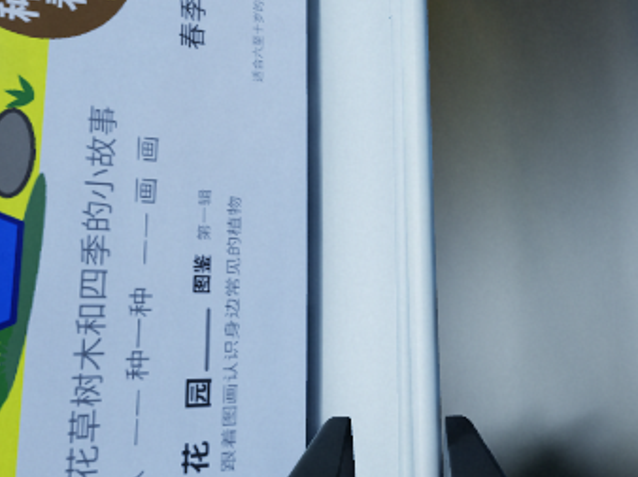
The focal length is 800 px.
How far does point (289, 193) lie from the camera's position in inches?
6.20

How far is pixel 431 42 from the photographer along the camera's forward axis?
0.499 feet

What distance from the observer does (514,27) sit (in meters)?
0.142

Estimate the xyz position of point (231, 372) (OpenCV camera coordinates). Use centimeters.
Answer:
(-1.5, 2.4, 14.9)

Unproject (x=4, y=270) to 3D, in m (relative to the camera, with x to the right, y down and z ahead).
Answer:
(-0.051, 0.005, 0.137)

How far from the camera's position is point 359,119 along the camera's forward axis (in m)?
0.159

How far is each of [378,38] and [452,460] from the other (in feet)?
0.304

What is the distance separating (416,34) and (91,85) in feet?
0.228

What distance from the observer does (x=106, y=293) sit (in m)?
0.142

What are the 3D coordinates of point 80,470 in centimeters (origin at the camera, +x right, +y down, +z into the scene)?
(-3.8, 3.7, 13.8)

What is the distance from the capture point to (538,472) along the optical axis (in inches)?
5.19

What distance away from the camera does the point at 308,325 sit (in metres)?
0.161

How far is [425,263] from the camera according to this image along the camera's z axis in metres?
0.098

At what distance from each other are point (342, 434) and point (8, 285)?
2.59 inches

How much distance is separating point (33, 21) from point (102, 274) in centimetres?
4.7

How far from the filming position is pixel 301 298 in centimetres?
15.6
